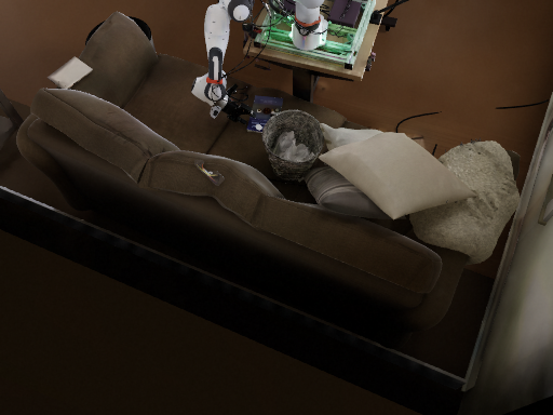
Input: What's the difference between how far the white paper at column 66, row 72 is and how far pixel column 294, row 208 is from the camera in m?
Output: 0.55
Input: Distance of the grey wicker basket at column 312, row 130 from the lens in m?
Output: 2.52
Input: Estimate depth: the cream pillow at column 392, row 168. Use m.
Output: 2.05
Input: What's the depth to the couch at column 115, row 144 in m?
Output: 2.25
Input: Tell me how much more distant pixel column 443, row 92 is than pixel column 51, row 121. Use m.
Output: 1.12
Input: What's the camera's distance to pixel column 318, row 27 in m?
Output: 2.52
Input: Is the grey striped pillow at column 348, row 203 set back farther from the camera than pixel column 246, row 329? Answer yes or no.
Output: No.
